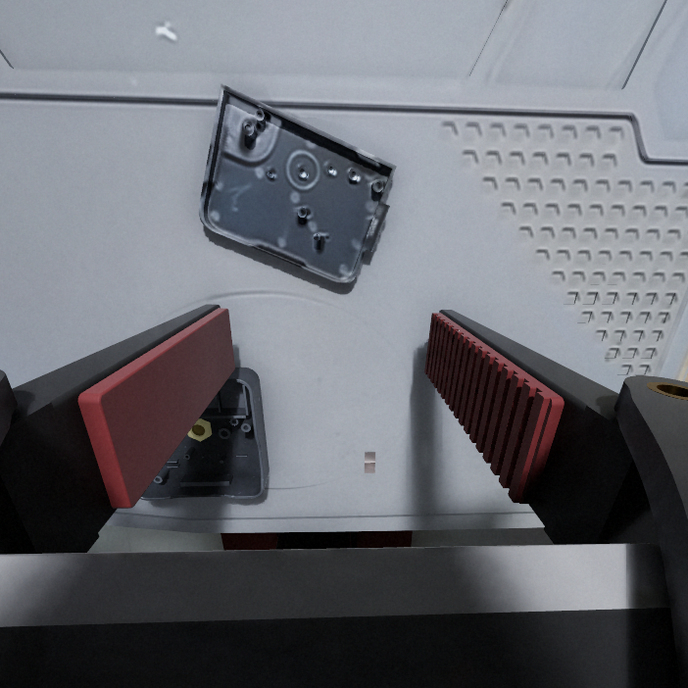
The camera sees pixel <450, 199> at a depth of 5.2 inches.
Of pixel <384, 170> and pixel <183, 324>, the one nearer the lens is pixel <183, 324>.
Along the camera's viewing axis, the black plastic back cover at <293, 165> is 5.0 inches out.
